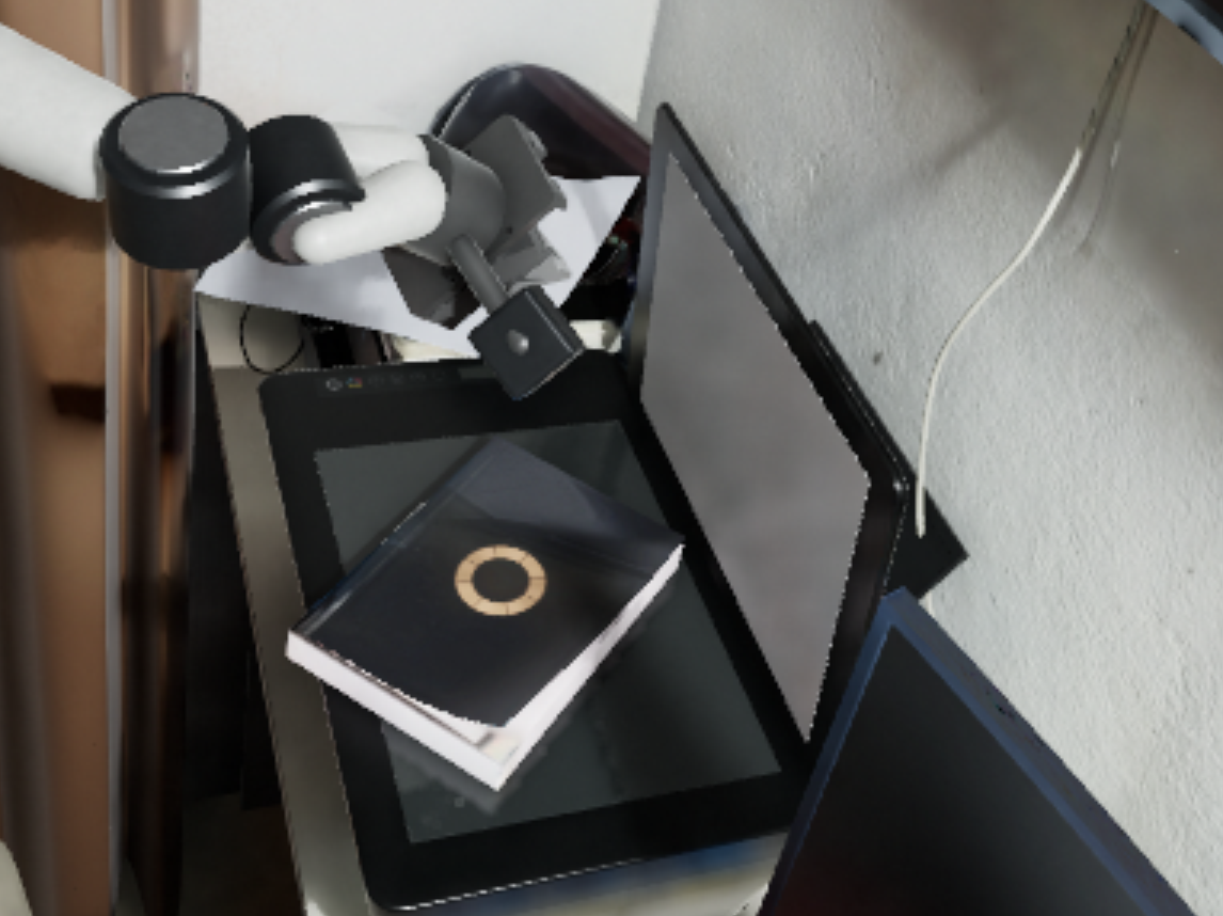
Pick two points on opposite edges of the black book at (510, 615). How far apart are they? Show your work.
Real size ≈ 15.6 cm
Edge pixels: (399, 525), (588, 678)
Size in pixels = sqrt((588 - 399)^2 + (678 - 525)^2) = 243 px
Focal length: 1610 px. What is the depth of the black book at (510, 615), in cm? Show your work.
Depth = focal length * real size / size in pixels = 1610 * 15.6 / 243 = 103.4 cm
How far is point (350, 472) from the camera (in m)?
1.088
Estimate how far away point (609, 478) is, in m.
1.128
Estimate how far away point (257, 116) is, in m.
1.390
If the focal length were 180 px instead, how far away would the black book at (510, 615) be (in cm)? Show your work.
Depth = focal length * real size / size in pixels = 180 * 15.6 / 243 = 11.6 cm
